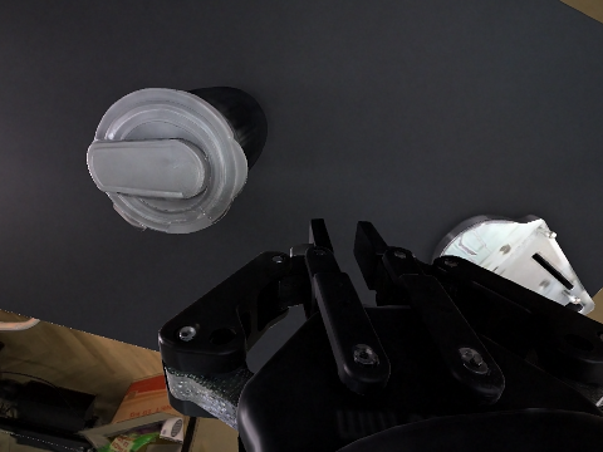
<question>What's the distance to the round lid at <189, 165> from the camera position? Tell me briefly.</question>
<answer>Looks like 16.6 centimetres.</answer>
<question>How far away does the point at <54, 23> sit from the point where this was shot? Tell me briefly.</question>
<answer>Somewhere near 32.8 centimetres.</answer>
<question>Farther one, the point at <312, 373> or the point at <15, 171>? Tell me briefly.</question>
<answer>The point at <15, 171> lies farther out.</answer>
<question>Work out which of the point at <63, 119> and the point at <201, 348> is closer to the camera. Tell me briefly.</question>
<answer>Going with the point at <201, 348>.</answer>
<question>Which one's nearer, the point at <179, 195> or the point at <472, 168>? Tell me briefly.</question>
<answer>The point at <179, 195> is closest.</answer>
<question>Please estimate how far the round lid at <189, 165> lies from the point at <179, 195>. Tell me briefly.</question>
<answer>~2.0 centimetres</answer>
